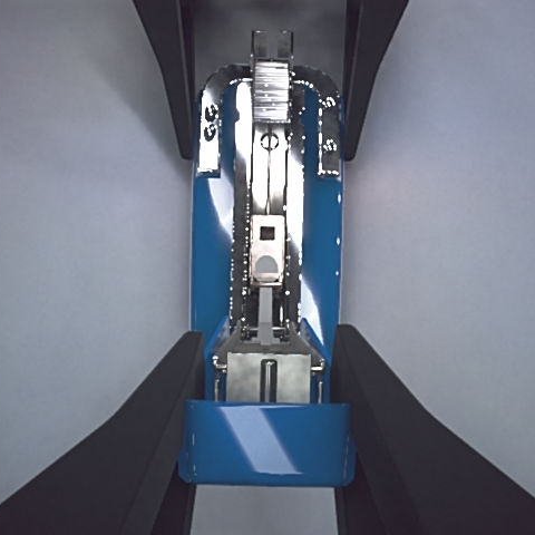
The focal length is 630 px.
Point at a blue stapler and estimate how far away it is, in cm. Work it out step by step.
Pixel: (254, 194)
Endpoints: (190, 256), (341, 262)
Size in pixels = sqrt((341 - 190)^2 + (262 - 256)^2) = 151 px
True size ≈ 5.3 cm
Distance from the camera = focal length * true size / size in pixels = 630 * 5.3 / 151 = 22.1 cm
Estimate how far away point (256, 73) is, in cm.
22.0
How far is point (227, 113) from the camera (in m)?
0.24
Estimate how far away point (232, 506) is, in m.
0.21
